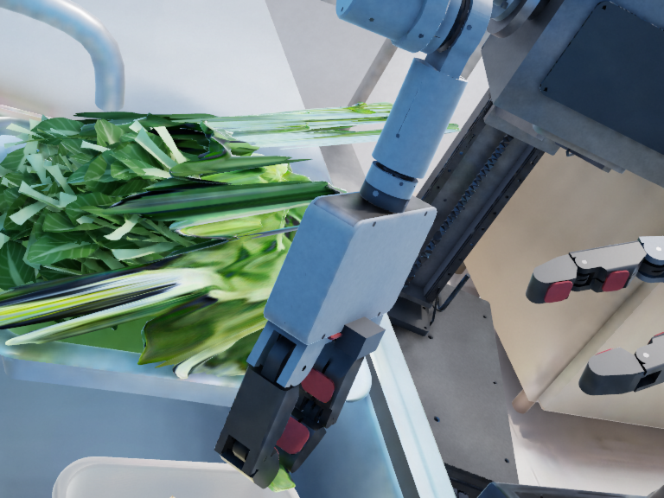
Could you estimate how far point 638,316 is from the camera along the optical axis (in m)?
2.197

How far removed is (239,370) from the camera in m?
0.946

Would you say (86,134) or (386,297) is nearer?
(386,297)

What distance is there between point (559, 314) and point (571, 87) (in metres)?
1.207

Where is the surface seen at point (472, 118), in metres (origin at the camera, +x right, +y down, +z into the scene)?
(0.244, -0.227, 1.605)

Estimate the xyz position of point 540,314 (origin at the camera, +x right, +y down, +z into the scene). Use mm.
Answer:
(548, 171, 2431)

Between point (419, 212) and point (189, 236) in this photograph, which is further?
point (189, 236)

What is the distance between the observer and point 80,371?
3.096 feet

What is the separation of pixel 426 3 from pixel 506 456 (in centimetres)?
115.4

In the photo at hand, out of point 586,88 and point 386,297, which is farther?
point 586,88

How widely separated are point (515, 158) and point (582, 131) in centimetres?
36.5

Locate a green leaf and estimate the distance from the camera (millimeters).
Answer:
(281, 482), 866 millimeters

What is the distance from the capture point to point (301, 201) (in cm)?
92.2

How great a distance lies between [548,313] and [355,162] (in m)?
0.721

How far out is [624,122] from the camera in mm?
1282

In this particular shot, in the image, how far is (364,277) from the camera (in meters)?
0.775

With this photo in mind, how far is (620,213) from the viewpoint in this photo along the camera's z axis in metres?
2.252

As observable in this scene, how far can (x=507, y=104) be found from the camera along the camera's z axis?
1.276 meters
